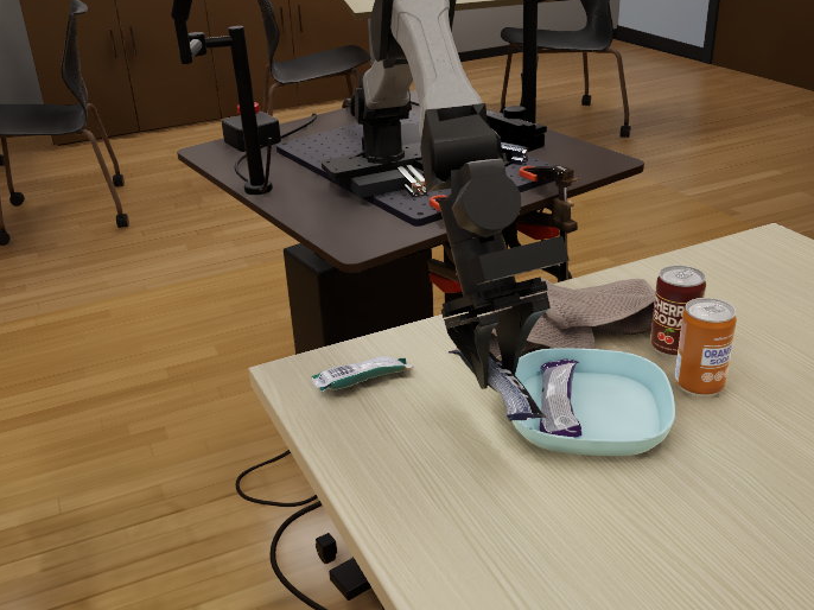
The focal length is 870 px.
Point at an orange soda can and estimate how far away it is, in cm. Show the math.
Position in the image: (711, 330)
Edge pixels: (699, 396), (712, 298)
Size in pixels = sqrt((712 - 699)**2 + (396 - 298)**2) = 99 px
Real size ~ 11.6 cm
Depth = focal length * real size / size in pixels = 870 * 11.6 / 99 = 101.9 cm
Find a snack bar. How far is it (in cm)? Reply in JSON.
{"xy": [513, 400], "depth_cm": 90.0}
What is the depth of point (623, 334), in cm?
115.4
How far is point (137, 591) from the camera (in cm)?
175.5
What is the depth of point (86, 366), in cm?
256.3
